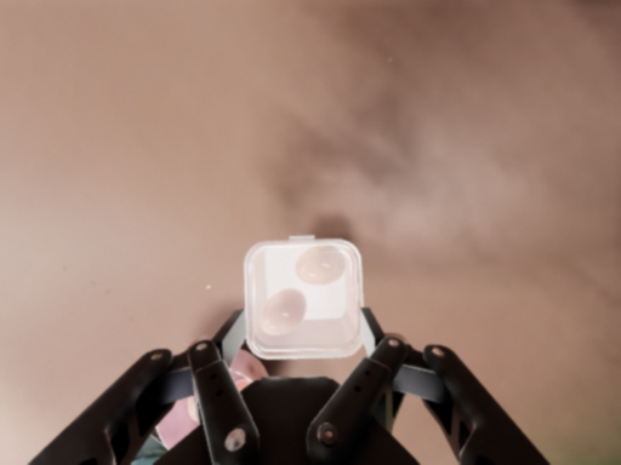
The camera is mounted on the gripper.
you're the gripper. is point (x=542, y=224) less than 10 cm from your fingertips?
No.
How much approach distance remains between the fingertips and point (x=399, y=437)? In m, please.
Approximately 0.070 m.
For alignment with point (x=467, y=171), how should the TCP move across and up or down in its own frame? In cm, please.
Right: 17.7 cm and up: 12.7 cm.
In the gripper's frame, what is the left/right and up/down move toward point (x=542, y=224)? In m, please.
Right: 0.266 m and up: 0.069 m.
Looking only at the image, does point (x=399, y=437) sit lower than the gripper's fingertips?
Yes.
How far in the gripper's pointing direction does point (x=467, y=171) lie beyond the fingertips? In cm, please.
Approximately 7.0 cm.
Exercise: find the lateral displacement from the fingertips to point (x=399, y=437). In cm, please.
Right: 11.8 cm.
